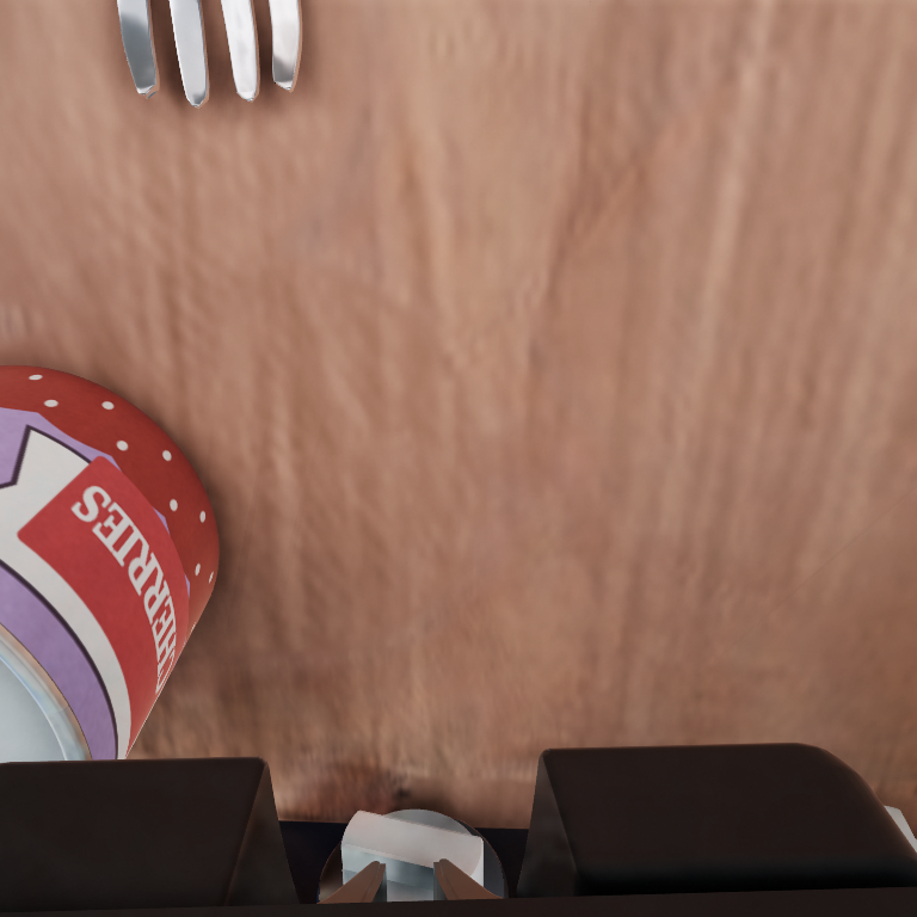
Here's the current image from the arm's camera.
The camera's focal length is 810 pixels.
In the gripper's own frame, what's the up/down move from the current aim to the utensil located at (190, 49)? Roughly is fine. Spell it out. -> Five inches up
How far do I need to slide sideways to line up with the point at (579, 196)? Roughly is fine. Spell it out. -> One inch right
In the wrist camera, up or down from the end effector centerline, how far is the point at (579, 196)? Roughly is fine. Spell it out. -> Five inches up
lateral delta fingertips to the utensil located at (190, 49)
Roughly is fine. Spell it out. -> One inch left
In the image from the wrist camera, what shift lines the gripper up on the point at (386, 407)? Roughly is fine. Spell it out. -> Zero inches left / three inches up
